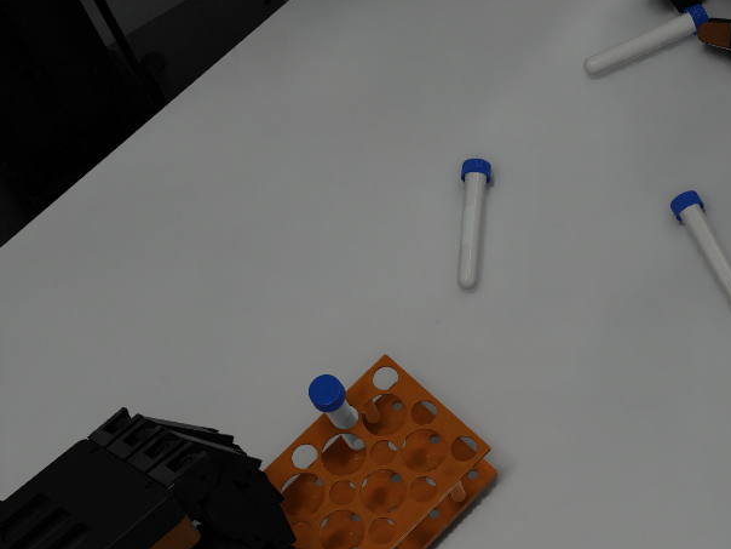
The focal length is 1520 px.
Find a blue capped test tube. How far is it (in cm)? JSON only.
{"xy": [592, 63], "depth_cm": 114.1}
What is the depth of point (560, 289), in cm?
107.5
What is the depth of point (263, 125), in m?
1.17
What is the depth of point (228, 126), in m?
1.17
